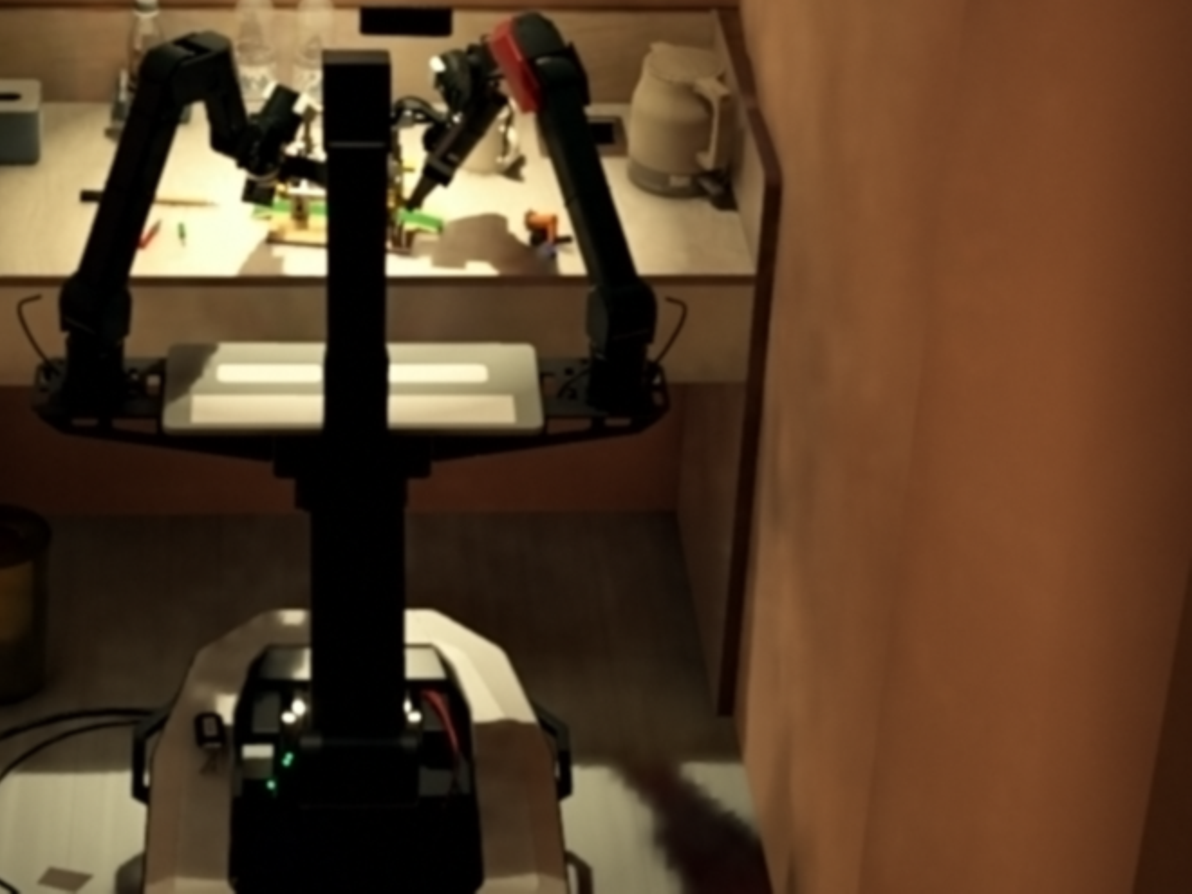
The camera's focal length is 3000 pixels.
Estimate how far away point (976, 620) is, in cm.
288.7
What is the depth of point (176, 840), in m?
3.766
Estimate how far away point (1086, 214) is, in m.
2.505
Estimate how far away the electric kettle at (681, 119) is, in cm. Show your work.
Real size ≈ 20.1 cm
Opposite edges: (671, 187), (693, 48)
Size in pixels = √((693 - 671)² + (187 - 48)²) = 141 px
Distance = focal length · real size / size in pixels = 3000 · 20.1 / 141 = 427.7 cm
